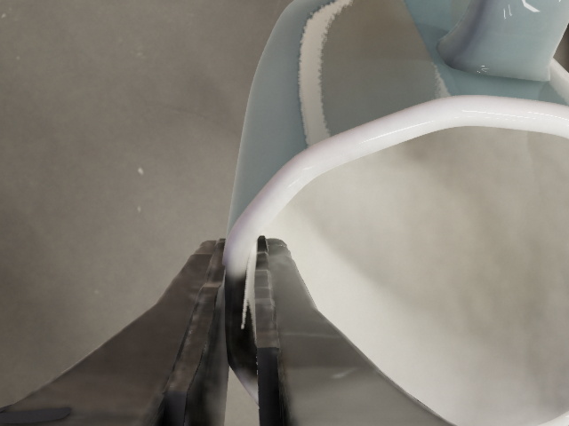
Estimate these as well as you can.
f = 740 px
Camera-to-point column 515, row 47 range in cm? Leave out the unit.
11
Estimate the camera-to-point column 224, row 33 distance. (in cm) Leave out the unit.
32
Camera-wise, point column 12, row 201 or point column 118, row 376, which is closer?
point column 118, row 376
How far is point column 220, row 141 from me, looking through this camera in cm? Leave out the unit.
33
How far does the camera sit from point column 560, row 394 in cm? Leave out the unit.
15
